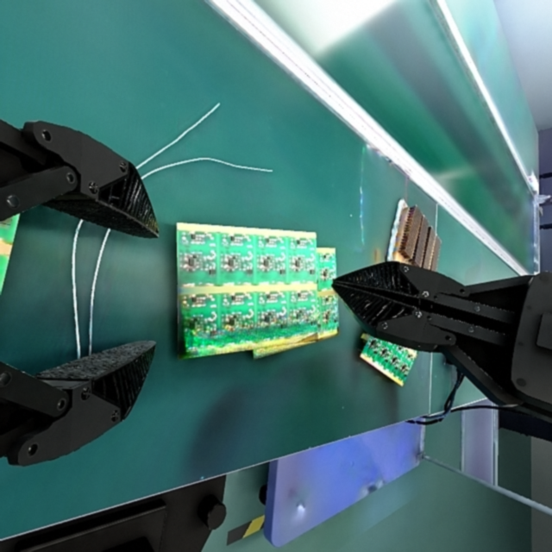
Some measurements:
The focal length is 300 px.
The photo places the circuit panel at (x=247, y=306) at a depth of 9.5 inches.
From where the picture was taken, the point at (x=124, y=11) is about 8.3 inches away.
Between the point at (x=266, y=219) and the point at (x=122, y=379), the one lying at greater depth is the point at (x=266, y=219).
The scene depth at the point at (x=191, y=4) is 9.6 inches.
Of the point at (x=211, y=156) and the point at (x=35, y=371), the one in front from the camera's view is the point at (x=35, y=371).
